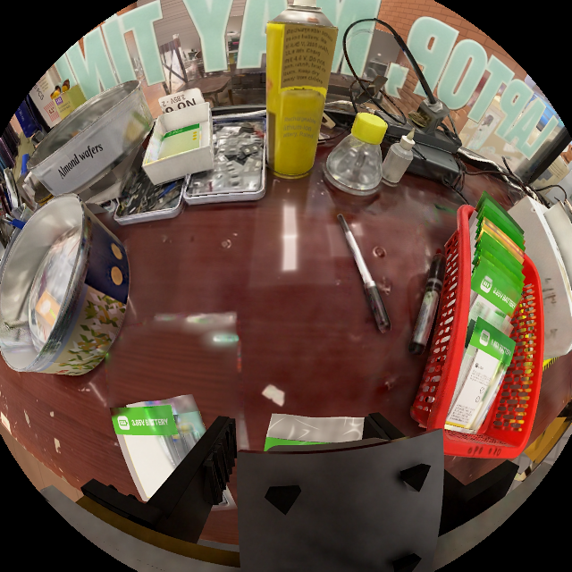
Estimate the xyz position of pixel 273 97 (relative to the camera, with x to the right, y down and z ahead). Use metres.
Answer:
(-0.013, -0.195, 0.171)

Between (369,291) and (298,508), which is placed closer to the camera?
(298,508)

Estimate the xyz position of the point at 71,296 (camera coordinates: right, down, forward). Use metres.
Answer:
(-0.175, 0.008, 0.120)

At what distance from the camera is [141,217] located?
0.231m

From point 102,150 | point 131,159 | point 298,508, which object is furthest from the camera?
point 131,159

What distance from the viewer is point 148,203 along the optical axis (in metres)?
0.245

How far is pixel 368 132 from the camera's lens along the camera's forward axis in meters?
0.200

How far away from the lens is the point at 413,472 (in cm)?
1.7

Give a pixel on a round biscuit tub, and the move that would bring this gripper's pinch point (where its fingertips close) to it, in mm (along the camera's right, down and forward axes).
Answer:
[96,304], offset (-184, -70, 49)

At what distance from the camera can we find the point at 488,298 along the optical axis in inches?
6.57

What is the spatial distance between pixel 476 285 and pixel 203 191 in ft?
1.090

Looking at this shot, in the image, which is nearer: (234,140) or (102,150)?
(102,150)

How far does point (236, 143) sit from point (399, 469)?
1.221 feet

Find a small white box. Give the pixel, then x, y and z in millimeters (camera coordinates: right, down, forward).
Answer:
(193, 109), at (-155, -295, 265)

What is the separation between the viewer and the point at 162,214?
0.763 feet

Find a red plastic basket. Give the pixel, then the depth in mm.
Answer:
(454,357), 133 mm

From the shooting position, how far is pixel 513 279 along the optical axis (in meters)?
0.162

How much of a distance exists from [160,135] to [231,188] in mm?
184

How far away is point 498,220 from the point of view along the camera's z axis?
0.172 metres

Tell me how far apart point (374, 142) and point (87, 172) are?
347 mm

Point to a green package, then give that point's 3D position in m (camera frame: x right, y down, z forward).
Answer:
[513,226], at (0.292, -0.076, 0.169)
